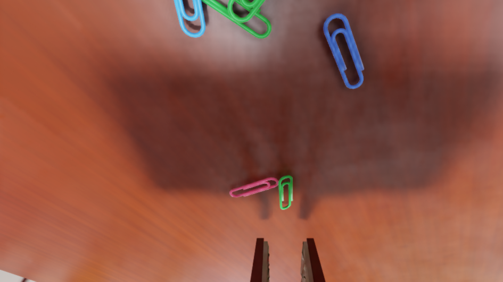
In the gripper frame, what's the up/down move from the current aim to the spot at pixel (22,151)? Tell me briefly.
That's 0.058m up, gripper frame.
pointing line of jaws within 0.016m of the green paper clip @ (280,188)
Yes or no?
no
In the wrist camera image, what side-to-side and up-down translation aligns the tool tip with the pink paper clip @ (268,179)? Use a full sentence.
Move 0.009m to the left and 0.040m up to align with the pink paper clip @ (268,179).
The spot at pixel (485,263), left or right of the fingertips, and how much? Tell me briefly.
Best guess: 0.163m to the right.
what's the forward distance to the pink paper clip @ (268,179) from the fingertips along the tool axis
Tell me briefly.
Estimated 0.011m.
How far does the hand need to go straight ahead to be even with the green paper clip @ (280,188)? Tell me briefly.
Still 0.010m.
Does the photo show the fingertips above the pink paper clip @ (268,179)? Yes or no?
No.
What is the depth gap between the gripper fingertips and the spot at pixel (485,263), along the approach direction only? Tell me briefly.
It's 0.047m.
